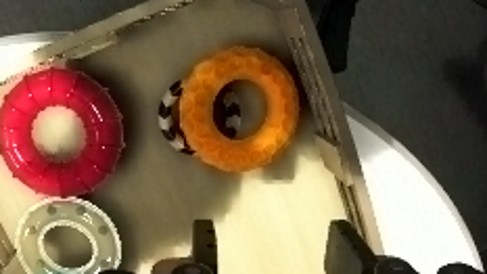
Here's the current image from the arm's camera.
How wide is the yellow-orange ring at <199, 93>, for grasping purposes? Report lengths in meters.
I'd say 0.084 m.
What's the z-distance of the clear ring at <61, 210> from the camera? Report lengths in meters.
Looks like 0.321 m.
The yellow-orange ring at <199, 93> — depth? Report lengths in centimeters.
Looks like 30.1 cm.
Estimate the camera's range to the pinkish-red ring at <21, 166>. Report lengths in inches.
I'd estimate 12.2 in.
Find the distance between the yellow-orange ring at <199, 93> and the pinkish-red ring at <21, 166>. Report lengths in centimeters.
13.6 cm
